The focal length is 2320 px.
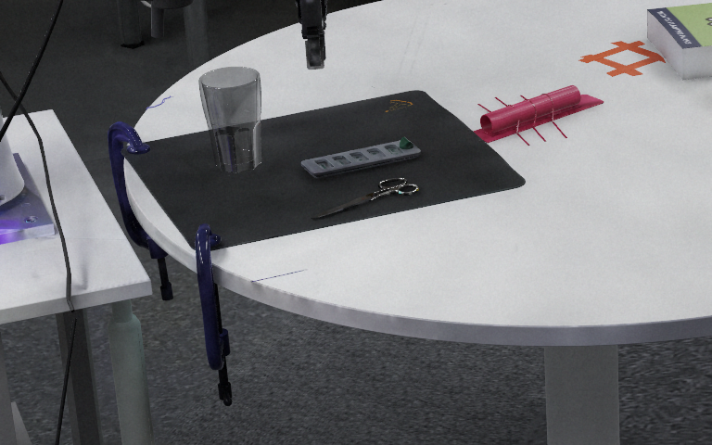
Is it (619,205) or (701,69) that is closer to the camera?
(619,205)

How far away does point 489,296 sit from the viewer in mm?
2600

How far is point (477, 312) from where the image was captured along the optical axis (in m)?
2.564

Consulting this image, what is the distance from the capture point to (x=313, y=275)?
2679mm

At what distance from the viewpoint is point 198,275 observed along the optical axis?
2.702 m

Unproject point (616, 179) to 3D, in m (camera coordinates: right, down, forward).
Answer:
(0.322, -0.053, 2.876)

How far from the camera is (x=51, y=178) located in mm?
2935

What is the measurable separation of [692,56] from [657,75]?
0.061m

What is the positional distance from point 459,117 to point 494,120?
0.093m

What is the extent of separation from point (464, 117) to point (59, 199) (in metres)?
0.571

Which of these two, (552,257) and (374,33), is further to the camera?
(374,33)

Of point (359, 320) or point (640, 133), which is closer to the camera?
point (359, 320)

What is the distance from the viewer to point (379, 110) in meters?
3.126

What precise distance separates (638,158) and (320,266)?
477mm

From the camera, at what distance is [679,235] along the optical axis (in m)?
2.716

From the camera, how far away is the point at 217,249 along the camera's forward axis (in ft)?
9.060

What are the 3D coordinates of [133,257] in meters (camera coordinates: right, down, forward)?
(-0.257, 0.040, 2.694)
